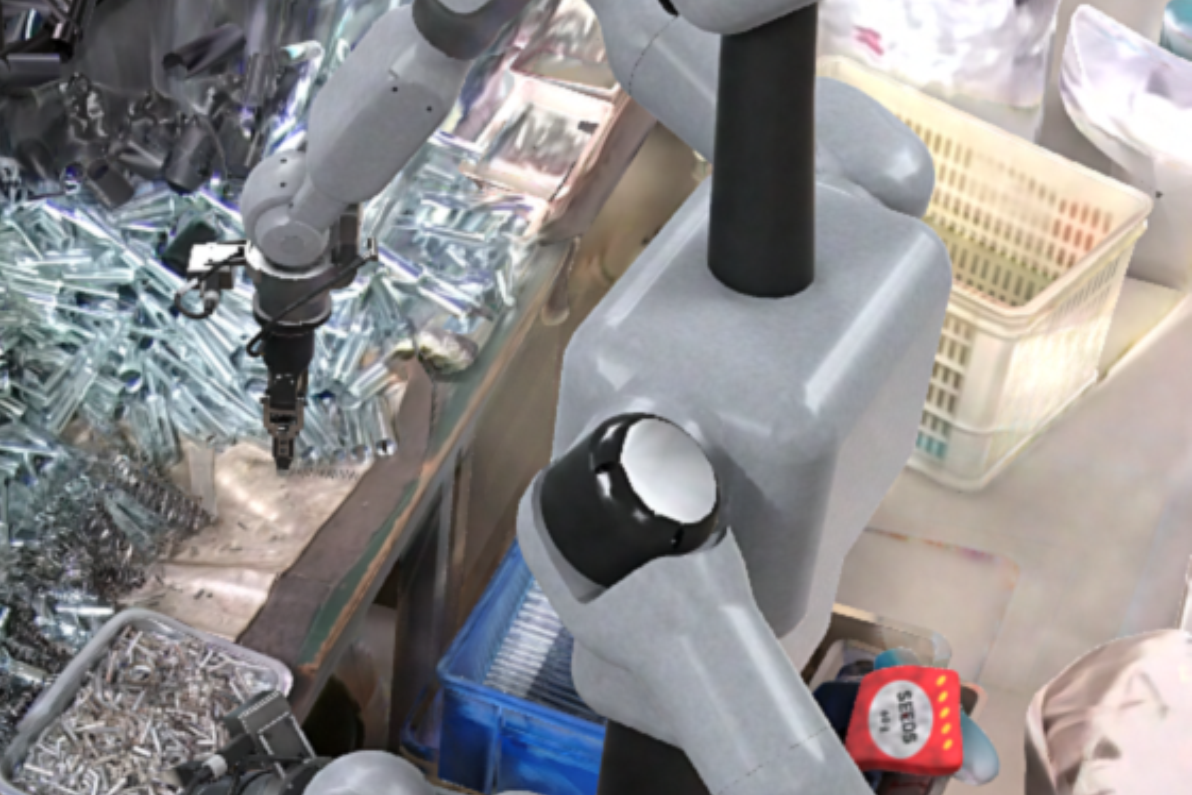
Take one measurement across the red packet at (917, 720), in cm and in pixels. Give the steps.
Actual span ≈ 10.7 cm
Edges: (850, 720), (960, 720)
Span in pixels = 960 - 850 = 110 px
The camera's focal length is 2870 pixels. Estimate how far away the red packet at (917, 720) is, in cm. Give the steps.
Distance from the camera = focal length * actual span / span in pixels = 2870 * 10.7 / 110 = 279.2 cm
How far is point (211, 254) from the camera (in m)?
2.55
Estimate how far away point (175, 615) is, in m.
2.56
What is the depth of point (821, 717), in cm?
181.5
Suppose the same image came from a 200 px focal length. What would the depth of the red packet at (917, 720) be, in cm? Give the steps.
Distance from the camera = focal length * actual span / span in pixels = 200 * 10.7 / 110 = 19.5 cm
